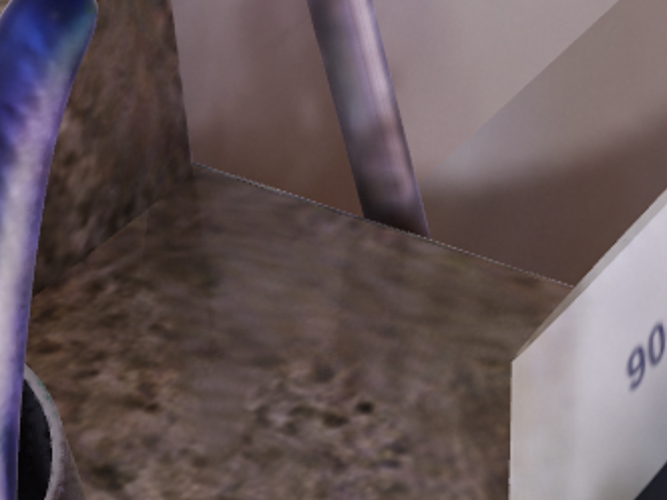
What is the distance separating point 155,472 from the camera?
368mm

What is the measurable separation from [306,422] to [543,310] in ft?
0.241

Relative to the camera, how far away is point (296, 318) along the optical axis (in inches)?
16.25

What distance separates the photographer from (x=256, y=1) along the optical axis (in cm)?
50.7

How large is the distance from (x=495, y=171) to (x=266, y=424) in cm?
34.4

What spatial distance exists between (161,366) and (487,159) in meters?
0.320

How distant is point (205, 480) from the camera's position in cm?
36.4

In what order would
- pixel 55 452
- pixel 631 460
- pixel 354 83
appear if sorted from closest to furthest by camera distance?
1. pixel 631 460
2. pixel 55 452
3. pixel 354 83

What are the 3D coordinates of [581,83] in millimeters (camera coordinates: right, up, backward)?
(120, 81, -755)

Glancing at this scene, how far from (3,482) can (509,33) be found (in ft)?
1.678

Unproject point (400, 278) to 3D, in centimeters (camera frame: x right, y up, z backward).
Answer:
(1.8, -0.8, -42.4)

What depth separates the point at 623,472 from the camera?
0.548 ft

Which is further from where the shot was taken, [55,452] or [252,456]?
[252,456]

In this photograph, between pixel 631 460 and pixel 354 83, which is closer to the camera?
pixel 631 460

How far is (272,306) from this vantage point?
1.370 ft

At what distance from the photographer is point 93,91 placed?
42.2cm

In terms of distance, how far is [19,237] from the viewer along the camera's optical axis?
0.168 metres
